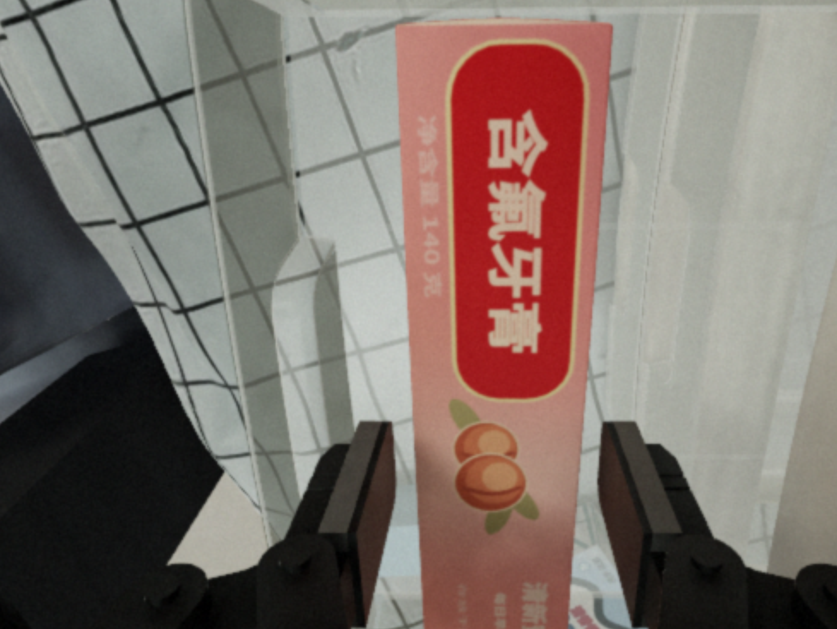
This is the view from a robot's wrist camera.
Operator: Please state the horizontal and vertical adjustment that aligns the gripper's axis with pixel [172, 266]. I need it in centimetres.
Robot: Left: 16.0 centimetres / down: 1.5 centimetres.
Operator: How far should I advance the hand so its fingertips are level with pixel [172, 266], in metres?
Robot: ~0.178 metres.
